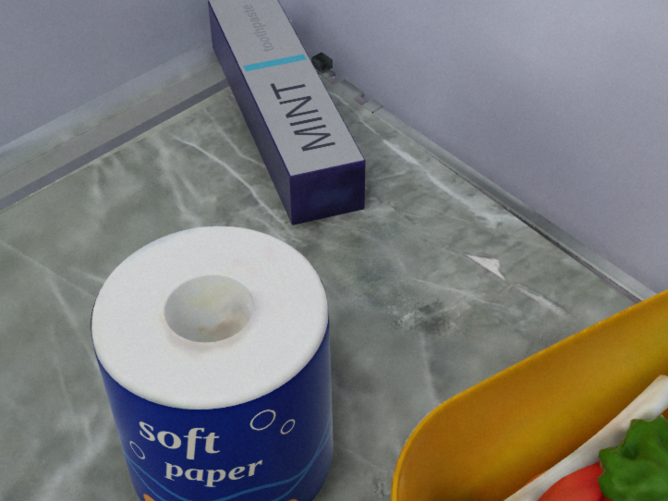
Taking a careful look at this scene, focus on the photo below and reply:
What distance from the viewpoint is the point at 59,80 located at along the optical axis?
2.438 feet

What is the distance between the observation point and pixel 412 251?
0.658 meters

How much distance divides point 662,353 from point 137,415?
9.57 inches

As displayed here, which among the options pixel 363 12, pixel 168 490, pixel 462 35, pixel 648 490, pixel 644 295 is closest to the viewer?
pixel 648 490

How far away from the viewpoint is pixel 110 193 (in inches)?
27.06

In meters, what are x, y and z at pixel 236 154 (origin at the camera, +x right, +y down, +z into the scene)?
(-0.063, -0.063, 0.714)

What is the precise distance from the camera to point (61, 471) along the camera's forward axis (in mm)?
548

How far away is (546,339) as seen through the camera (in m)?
0.614

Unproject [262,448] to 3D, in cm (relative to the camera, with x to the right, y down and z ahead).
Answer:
(-3.1, 8.7, 47.6)

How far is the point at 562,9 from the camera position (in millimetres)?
657

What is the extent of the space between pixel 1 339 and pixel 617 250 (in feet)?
1.242

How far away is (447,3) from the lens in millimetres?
720

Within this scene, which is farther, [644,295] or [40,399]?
[644,295]

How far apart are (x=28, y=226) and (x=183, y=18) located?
0.692ft

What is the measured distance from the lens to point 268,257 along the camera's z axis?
498 mm

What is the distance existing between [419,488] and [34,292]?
285mm
